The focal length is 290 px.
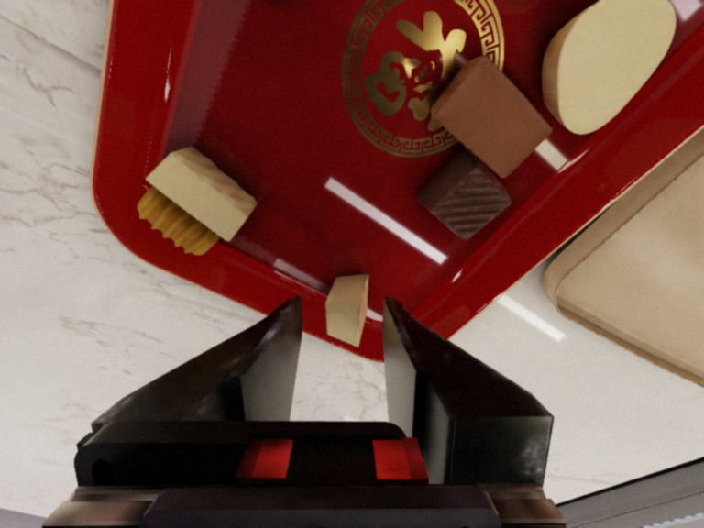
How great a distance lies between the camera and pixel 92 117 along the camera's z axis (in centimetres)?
11.7

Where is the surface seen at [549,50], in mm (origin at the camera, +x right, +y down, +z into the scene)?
(63, -68, 92)

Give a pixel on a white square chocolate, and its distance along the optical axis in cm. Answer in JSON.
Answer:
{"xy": [352, 299], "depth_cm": 13.2}

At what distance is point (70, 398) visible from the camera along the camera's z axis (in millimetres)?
229

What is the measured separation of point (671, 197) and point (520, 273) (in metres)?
0.075

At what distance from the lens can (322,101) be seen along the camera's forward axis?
108 millimetres

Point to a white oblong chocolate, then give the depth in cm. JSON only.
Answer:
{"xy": [187, 182], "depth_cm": 10.7}

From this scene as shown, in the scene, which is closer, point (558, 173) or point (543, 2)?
point (543, 2)

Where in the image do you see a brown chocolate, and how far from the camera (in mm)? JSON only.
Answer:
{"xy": [496, 126], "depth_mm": 98}

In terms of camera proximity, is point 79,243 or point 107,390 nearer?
point 79,243

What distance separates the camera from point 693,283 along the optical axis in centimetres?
15.2

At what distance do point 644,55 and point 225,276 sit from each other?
17.2 centimetres

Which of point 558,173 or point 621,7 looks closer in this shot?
point 621,7

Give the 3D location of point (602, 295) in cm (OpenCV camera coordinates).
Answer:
(13.6, 1.7, 15.8)

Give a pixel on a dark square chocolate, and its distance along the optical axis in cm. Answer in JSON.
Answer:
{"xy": [467, 179], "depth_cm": 10.7}

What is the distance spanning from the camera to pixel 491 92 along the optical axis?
92mm

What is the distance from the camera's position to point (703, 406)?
21.2cm

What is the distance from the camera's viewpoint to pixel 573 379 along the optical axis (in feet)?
0.653

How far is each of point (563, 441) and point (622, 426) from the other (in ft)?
0.145

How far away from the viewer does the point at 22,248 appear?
0.153m

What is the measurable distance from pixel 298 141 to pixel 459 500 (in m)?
0.117
